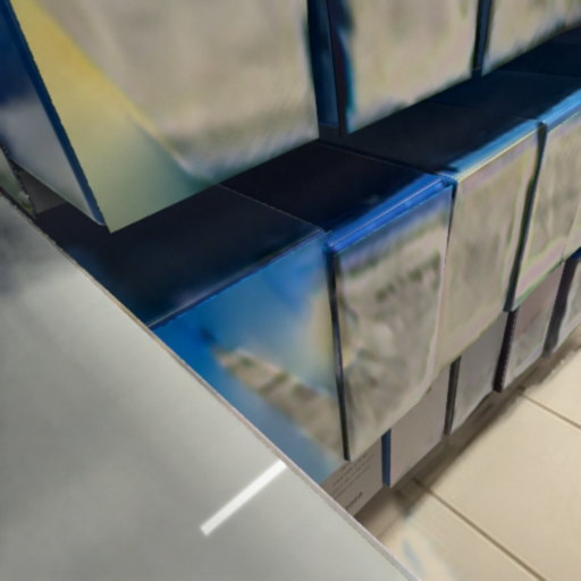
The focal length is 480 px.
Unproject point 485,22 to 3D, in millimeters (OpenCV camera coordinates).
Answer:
(134, -185, 332)

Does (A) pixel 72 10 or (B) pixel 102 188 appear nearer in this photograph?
(A) pixel 72 10

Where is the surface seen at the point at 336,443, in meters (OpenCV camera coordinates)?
(0.042, 0.138, 0.436)

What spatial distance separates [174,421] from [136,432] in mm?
11

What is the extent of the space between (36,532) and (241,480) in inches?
1.99

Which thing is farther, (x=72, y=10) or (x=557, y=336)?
(x=557, y=336)

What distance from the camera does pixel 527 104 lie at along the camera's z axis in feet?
1.62

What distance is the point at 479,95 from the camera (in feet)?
1.74

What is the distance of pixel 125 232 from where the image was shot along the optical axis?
1.157 feet

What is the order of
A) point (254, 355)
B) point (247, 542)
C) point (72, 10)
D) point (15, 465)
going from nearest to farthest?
point (247, 542), point (15, 465), point (72, 10), point (254, 355)

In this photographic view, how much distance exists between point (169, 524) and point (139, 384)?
50mm

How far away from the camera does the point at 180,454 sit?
13.0 cm

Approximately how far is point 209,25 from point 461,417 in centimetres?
78.2

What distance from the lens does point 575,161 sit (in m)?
0.54

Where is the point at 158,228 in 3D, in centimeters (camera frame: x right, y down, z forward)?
(-9.6, -4.5, 35.0)

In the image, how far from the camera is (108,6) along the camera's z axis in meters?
0.17

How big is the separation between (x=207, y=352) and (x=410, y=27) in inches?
8.94

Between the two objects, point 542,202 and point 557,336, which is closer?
point 542,202

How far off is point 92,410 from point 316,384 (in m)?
0.25

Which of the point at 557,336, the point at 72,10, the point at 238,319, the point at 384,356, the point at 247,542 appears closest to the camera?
the point at 247,542

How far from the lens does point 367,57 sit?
0.27 m

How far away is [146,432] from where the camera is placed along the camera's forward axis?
137 millimetres

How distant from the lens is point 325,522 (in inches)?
4.35
